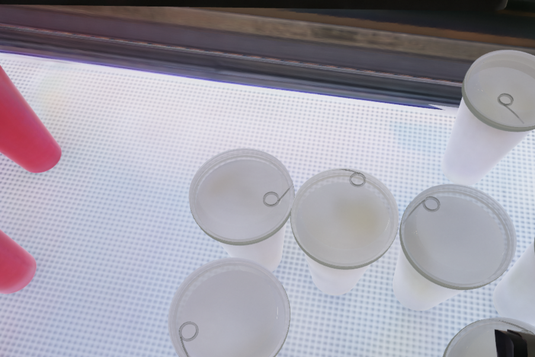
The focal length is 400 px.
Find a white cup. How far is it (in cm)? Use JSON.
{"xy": [497, 111], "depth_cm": 37.5}
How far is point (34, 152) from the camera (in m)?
0.496
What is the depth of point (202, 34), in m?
0.543
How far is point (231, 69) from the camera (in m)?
0.586
